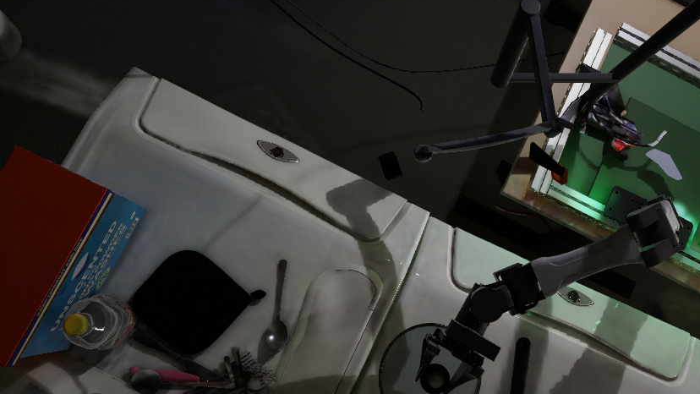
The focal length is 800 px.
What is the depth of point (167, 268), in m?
1.508
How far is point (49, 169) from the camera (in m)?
1.240
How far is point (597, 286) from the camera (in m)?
2.573
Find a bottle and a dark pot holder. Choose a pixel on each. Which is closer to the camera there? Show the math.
Bottle: at (104, 330), depth ≈ 132.2 cm
Dark pot holder: at (188, 306), depth ≈ 150.2 cm
Compare the depths: 132.2 < 150.2
Answer: bottle
